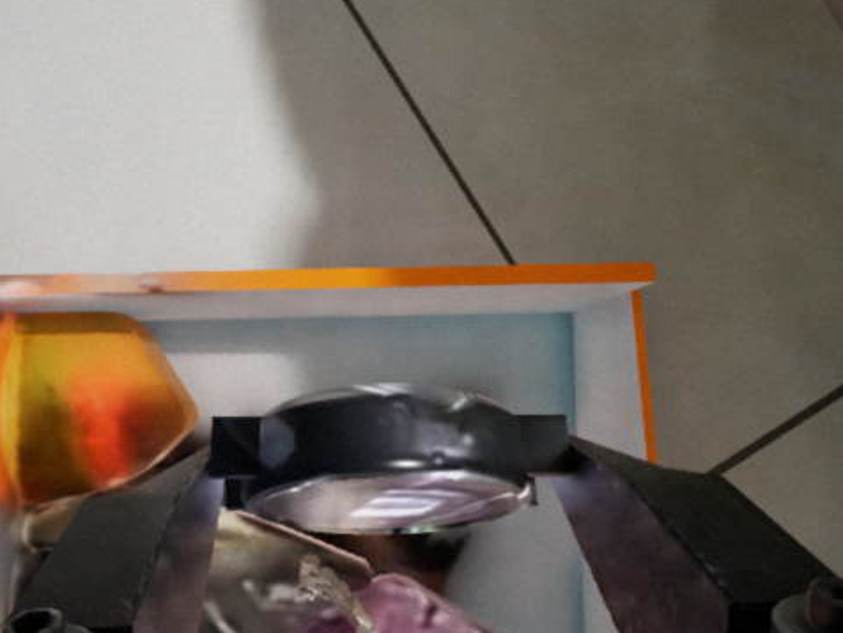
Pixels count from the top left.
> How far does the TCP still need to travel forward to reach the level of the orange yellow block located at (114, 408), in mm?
91
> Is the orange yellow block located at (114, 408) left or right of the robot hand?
left
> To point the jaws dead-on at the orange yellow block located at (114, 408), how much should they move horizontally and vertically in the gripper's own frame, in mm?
left by 69, then down by 24
